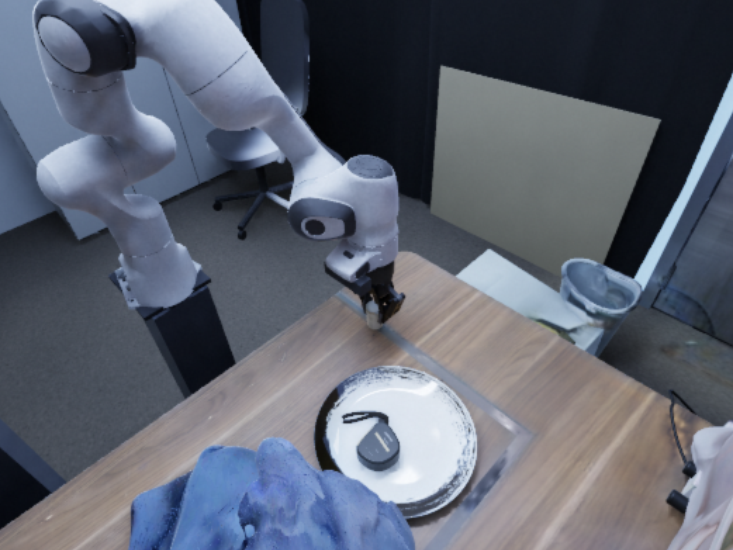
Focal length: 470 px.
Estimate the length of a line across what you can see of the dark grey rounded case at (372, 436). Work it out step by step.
Actual span ≈ 11.0 cm
Edge pixels: (361, 410), (386, 469)
Span in the image = sqrt((386 - 361)^2 + (469 - 410)^2) = 64 px
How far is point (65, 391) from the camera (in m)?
1.971
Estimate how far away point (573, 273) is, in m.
1.780
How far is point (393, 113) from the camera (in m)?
2.566
